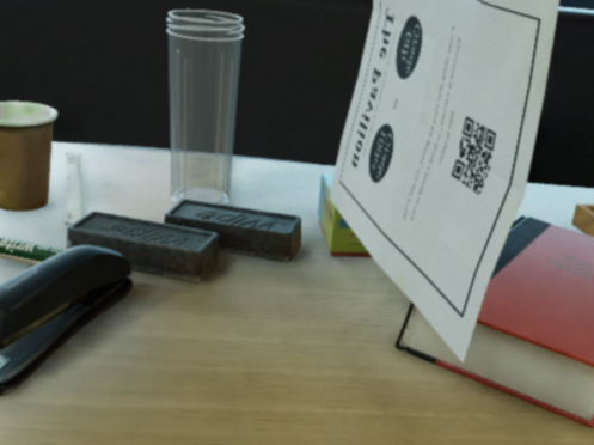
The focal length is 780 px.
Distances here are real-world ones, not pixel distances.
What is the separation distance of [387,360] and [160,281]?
217 mm

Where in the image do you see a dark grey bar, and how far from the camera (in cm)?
(263,232), 73.5 cm

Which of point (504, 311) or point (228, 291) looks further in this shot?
point (228, 291)

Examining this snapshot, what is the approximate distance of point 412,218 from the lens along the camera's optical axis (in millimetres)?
529

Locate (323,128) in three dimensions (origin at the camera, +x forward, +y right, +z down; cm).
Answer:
(200.0, 6.8, -23.8)

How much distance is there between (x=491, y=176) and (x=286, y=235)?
30.8 centimetres

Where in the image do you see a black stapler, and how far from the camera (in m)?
(49,302), 0.553 m

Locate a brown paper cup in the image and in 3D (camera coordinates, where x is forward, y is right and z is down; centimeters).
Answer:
(8,139), at (76.6, -27.7, -7.9)

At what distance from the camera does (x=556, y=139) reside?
1.998 meters

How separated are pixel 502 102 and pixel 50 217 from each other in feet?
1.689

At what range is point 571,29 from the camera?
1.944 meters

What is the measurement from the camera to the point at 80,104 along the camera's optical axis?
6.546 ft

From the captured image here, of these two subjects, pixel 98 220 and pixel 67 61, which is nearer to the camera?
pixel 98 220

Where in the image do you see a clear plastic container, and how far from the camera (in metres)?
(190, 68), 0.789 metres

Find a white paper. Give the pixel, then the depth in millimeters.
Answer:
(417, 123), 541 millimeters

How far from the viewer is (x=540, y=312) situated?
58.0cm

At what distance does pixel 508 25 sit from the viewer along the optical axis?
431 mm

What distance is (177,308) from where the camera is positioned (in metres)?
0.644

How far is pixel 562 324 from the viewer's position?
56.5cm

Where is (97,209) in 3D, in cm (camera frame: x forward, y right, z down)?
(82.6, -20.9, -1.3)

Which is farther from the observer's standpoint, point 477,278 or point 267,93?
point 267,93

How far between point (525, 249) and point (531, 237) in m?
0.032
